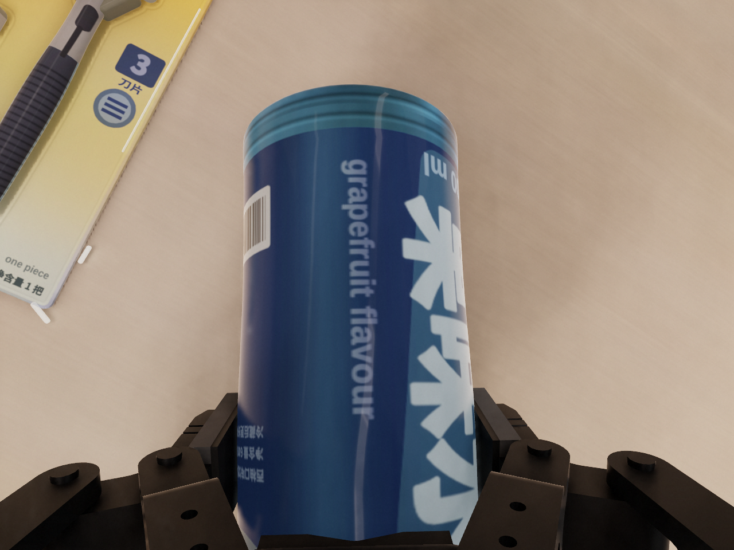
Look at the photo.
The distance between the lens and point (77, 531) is 93 millimetres.
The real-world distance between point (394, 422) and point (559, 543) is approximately 40 millimetres.
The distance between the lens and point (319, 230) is 120 millimetres.
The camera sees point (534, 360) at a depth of 235 millimetres.
